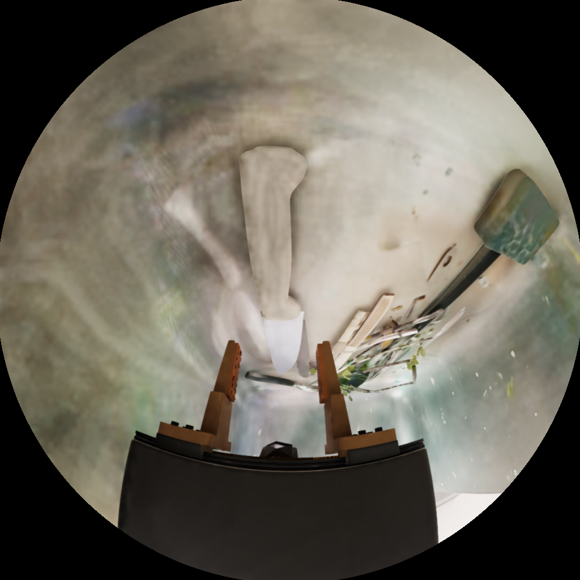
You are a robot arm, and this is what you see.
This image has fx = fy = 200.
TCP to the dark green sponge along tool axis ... 0.023 m
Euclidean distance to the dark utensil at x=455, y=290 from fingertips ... 0.181 m
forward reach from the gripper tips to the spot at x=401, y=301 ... 0.061 m
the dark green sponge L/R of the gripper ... Right
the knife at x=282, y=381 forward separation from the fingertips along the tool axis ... 0.070 m
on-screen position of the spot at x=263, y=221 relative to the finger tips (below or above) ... Above
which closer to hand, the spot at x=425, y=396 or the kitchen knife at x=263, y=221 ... The kitchen knife at x=263, y=221
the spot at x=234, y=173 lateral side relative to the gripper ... Left
